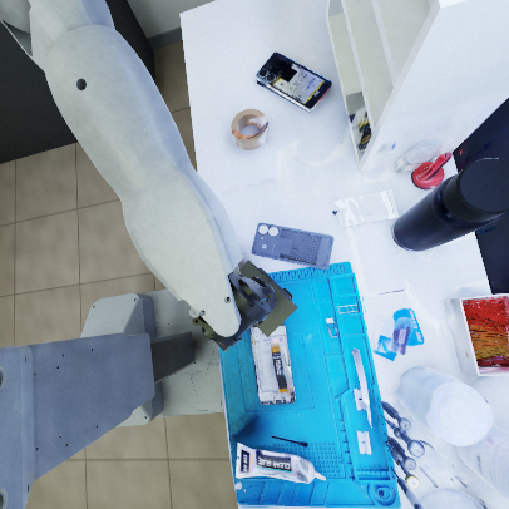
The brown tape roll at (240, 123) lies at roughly 692 mm from the camera.
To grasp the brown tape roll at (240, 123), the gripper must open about 86 mm.
